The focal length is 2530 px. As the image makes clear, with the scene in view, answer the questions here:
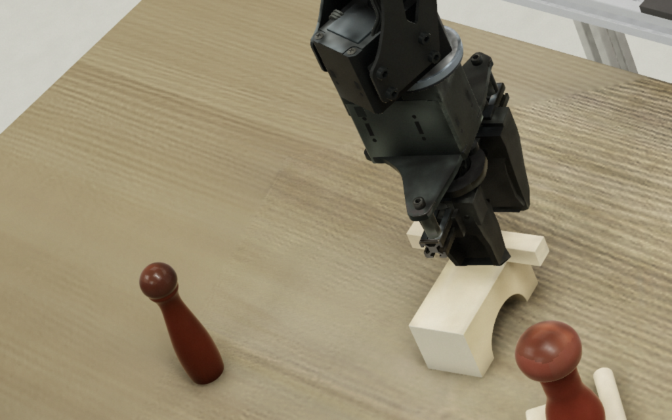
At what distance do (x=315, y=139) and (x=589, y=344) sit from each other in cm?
23.6

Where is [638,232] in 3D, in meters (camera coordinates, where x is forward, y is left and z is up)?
(1.179, -0.141, -0.011)

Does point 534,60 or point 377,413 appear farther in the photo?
point 534,60

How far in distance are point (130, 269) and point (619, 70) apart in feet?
0.875

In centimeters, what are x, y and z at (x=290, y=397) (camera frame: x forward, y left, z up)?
(117.8, 2.1, -8.7)

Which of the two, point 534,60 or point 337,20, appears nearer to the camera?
point 337,20

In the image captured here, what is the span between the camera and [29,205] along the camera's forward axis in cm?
135.6

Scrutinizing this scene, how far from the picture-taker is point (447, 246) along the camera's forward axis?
1.086 m

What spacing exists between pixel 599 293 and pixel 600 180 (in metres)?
0.077

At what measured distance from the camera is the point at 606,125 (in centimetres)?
124.2

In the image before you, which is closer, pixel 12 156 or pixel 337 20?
pixel 337 20

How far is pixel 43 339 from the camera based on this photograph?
1.270 meters

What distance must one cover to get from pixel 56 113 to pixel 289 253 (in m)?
0.217

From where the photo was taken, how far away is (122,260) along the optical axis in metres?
1.294

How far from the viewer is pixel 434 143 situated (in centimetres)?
108.9

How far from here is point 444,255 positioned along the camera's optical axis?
3.562 feet

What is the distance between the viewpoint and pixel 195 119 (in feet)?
4.465
